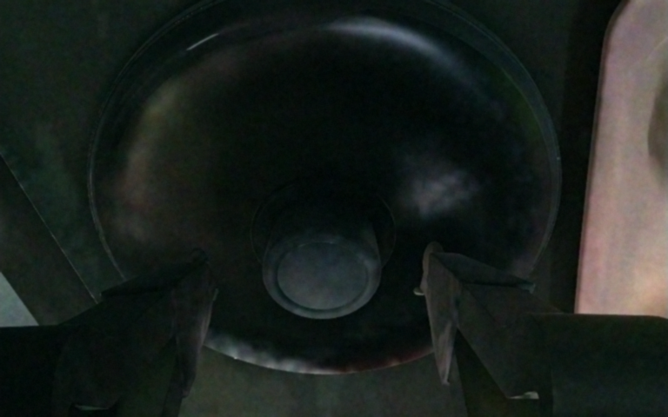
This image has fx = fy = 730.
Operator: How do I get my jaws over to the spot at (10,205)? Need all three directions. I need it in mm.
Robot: left: 80; up: 8; forward: 25
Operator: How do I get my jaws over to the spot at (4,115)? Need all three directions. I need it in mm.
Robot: left: 73; up: 34; forward: 16
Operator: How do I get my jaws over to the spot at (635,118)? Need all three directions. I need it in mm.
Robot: right: 71; up: 35; forward: 6
